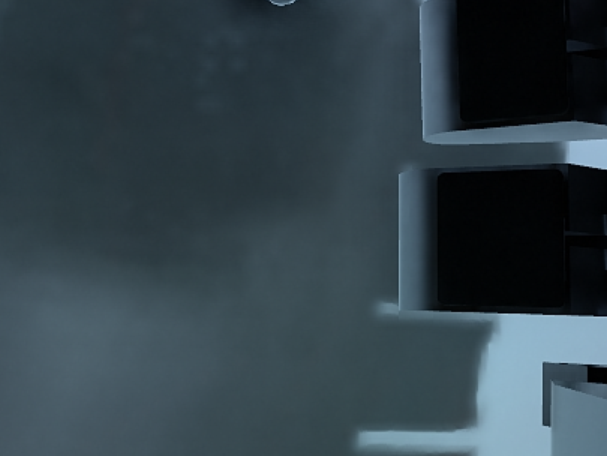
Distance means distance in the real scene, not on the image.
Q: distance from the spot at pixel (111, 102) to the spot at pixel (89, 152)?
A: 0.4 inches
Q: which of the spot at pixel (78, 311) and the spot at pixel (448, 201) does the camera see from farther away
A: the spot at pixel (78, 311)
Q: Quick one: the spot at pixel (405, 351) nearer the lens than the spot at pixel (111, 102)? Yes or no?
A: no
